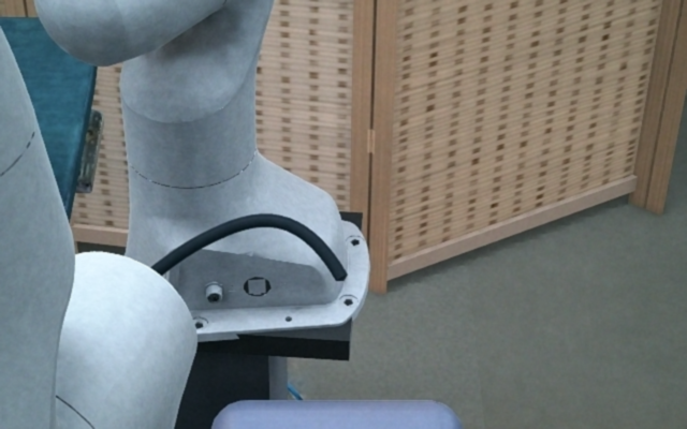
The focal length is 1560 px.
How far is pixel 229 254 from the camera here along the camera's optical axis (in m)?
1.315

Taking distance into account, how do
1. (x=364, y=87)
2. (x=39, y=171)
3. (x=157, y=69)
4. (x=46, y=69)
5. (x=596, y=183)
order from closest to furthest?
(x=39, y=171) < (x=157, y=69) < (x=46, y=69) < (x=364, y=87) < (x=596, y=183)

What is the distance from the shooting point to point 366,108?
2247 mm

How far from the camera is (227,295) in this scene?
1.345 meters

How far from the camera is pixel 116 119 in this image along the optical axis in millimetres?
2348

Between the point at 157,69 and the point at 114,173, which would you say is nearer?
the point at 157,69

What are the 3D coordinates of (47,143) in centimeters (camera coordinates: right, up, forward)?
(-30.0, 7.2, 157.7)

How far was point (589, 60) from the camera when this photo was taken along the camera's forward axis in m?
2.389

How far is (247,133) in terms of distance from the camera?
4.209 ft

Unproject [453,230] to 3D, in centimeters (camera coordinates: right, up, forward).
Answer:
(17.5, -2.5, 247.1)

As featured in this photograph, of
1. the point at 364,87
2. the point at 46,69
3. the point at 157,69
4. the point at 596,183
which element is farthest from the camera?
the point at 596,183

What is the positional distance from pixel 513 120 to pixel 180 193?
3.860ft

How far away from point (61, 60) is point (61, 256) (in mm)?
998

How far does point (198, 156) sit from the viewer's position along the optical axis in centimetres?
126.0

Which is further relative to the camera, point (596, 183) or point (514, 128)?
point (596, 183)

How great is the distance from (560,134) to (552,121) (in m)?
0.039

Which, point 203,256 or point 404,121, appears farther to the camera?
point 404,121

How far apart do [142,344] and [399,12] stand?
54.08 inches

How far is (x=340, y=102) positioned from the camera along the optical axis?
7.417ft

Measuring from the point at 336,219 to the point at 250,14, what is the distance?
0.759ft

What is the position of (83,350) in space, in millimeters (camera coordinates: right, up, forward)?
(-134, -70, 800)

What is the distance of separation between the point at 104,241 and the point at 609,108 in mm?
836

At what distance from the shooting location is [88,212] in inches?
97.72
